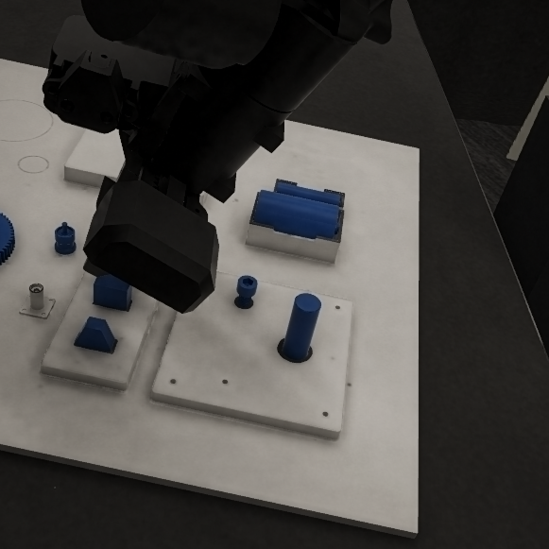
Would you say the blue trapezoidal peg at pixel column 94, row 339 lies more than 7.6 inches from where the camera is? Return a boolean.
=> true
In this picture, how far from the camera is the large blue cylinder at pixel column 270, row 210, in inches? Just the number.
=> 21.6
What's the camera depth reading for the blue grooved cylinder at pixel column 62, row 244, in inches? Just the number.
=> 20.4
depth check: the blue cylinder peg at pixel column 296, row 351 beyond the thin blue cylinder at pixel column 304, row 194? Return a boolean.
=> false
